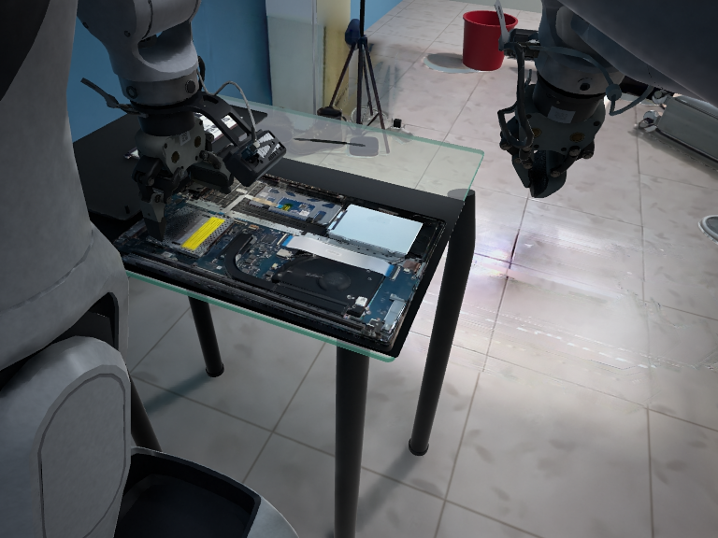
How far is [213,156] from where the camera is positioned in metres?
0.602

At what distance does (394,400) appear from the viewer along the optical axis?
1376mm

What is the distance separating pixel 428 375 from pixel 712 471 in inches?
31.50

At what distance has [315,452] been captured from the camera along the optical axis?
1.254 meters

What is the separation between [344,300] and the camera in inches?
22.16

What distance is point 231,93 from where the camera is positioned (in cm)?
234.7

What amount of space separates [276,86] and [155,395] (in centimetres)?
163.1

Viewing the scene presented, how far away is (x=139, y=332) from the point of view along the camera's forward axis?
151.9 cm

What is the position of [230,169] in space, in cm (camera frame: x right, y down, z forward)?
(-13.3, -10.3, 52.9)

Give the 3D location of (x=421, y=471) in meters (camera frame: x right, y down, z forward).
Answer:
(0.149, 0.486, 1.228)

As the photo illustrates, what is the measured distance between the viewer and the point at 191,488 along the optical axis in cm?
94.4

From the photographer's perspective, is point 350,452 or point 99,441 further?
point 350,452

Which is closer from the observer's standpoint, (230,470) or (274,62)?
(230,470)

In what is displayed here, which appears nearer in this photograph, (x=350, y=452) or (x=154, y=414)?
(x=350, y=452)

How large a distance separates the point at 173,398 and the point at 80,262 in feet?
3.521

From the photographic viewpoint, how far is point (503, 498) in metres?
1.186

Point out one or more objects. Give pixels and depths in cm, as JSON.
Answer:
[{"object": "silver drive caddy", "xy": [392, 239], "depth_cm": 65.0}, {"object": "laptop wide ribbon cable", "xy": [372, 265], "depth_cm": 60.8}, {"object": "perforated metal shield", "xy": [196, 237], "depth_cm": 63.2}]

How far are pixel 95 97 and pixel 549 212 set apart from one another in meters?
1.703
